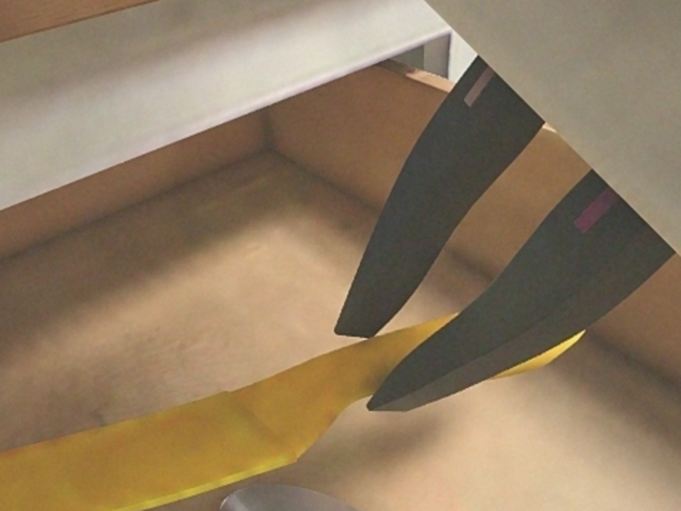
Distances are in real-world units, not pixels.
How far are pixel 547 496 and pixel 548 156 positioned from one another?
0.491 ft

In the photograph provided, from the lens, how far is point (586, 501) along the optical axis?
0.235m

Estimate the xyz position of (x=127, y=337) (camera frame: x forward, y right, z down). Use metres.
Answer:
(0.319, -0.116, 0.045)

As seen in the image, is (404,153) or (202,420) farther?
(404,153)

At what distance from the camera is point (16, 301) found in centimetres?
34.6

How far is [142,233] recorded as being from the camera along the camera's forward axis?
15.58 inches

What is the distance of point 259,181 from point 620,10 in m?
0.336

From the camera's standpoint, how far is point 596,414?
268 millimetres

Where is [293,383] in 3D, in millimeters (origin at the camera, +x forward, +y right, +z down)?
(194, -16, 42)

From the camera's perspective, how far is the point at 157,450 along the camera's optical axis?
17.4 centimetres

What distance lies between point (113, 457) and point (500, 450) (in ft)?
0.532

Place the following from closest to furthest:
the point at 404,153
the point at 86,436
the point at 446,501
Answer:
the point at 86,436 < the point at 446,501 < the point at 404,153

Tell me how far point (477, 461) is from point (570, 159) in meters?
0.140

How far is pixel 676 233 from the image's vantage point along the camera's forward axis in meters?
0.110

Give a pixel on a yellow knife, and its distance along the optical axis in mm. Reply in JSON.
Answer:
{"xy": [94, 473], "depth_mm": 167}

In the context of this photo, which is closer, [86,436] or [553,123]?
[553,123]

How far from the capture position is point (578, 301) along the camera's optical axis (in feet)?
0.454

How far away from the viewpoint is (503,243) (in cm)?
32.6
